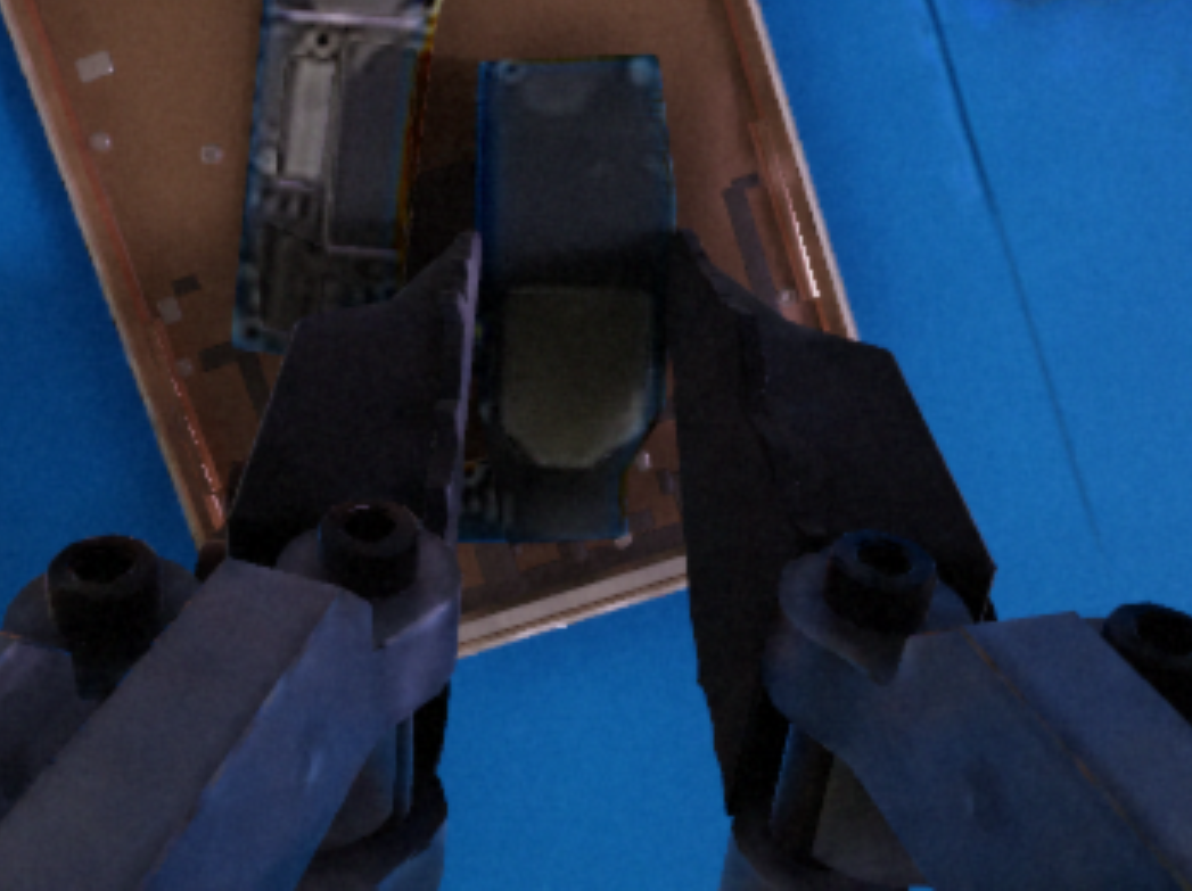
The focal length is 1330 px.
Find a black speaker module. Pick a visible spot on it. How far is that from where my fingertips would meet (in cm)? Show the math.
Where the fingertips would meet: pixel (572, 250), depth ≈ 13.3 cm
Black speaker module: pixel (602, 271), depth ≈ 12.9 cm
Forward = object depth - fingertip depth = 12.9 - 13.3 = -0.4 cm
Right of the fingertips ≈ 0.3 cm
Down from the fingertips ≈ 0.2 cm
Total distance = sqrt(forward^2 + right^2 + down^2) = sqrt((-0.4)^2 + 0.3^2 + 0.2^2) = 0.5 cm
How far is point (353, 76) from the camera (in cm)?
13.8
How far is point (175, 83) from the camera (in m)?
0.143
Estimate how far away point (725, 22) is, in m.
0.140
